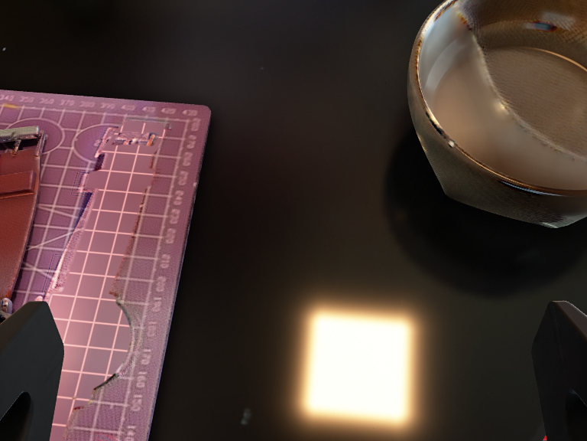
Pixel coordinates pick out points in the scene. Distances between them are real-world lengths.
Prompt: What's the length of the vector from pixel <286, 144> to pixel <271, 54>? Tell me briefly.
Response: About 2.1 in, straight-line.

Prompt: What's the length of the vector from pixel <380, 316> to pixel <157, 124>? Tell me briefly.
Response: About 5.3 in, straight-line.

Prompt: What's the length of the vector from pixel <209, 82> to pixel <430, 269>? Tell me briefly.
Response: About 5.5 in, straight-line.

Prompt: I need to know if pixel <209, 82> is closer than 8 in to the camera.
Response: No.

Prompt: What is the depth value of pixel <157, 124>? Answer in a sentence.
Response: It's 11.5 in away.

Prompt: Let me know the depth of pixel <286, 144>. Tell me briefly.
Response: Looks like 11.4 in.

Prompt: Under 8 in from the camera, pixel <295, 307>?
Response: No.

